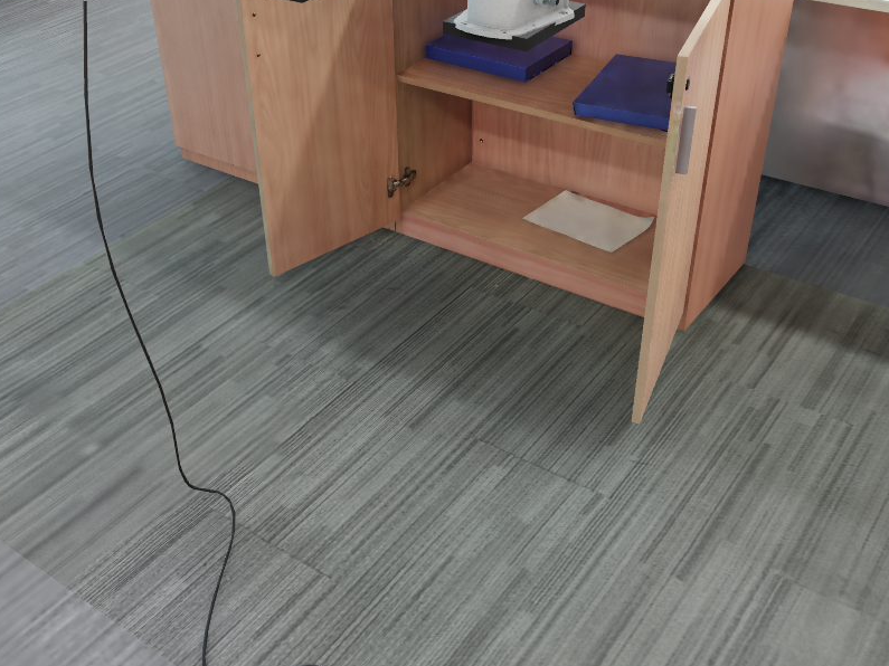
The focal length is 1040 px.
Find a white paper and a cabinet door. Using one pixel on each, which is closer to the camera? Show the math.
White paper: pixel (609, 224), depth ≈ 286.8 cm
Cabinet door: pixel (694, 102), depth ≈ 194.5 cm
Comparison: 194.5 < 286.8
Answer: cabinet door
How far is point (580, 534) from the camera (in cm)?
204.5
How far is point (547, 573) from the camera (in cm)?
196.9
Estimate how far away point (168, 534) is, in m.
2.096
